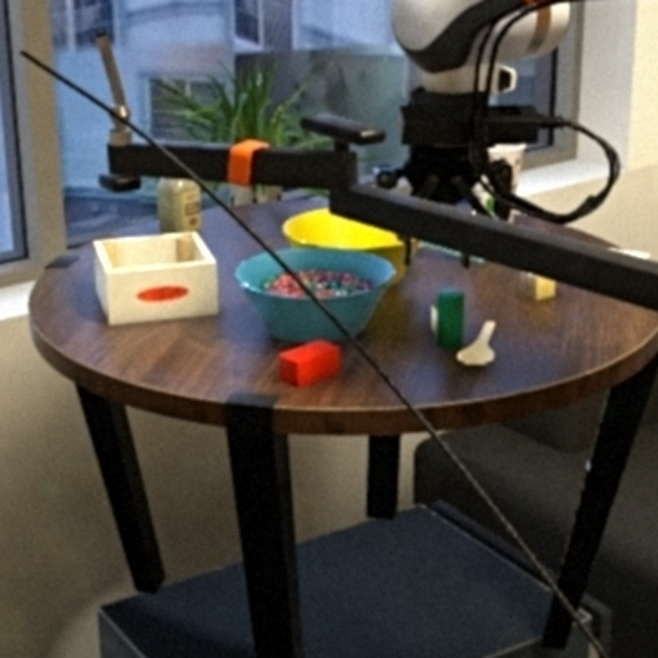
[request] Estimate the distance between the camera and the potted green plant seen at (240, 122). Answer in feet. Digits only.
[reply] 7.6
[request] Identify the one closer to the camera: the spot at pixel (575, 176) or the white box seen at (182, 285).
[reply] white box seen at (182, 285)
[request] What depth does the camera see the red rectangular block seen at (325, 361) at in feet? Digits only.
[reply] 4.7
